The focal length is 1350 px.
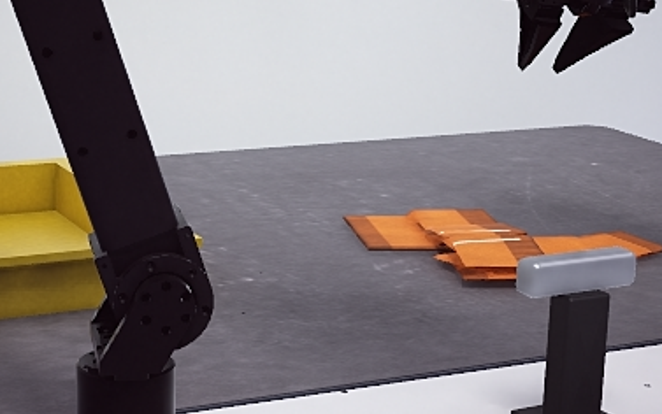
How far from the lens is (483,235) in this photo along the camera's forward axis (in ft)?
4.375

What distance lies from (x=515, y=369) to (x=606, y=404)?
89 millimetres

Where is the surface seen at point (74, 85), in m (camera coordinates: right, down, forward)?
(-0.145, -0.069, 0.759)

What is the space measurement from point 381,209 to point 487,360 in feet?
1.590

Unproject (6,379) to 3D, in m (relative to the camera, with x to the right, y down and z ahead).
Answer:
(-0.237, 0.126, 0.976)

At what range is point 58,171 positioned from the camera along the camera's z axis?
4.680 ft

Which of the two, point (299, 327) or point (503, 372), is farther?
point (299, 327)

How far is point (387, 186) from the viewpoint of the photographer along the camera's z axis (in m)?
1.648

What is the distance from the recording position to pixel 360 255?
4.417 feet

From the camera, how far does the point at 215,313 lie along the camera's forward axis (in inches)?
45.23

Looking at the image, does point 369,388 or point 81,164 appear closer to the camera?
point 81,164

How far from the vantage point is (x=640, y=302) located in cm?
123.6

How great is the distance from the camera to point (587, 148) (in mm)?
1941

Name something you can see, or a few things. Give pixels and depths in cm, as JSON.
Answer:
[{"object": "orange garment", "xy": [473, 249], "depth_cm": 129.3}]

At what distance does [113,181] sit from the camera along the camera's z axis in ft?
2.548

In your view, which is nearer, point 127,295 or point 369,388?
point 127,295

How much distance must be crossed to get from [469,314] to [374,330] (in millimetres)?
99

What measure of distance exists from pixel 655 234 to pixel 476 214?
0.632ft
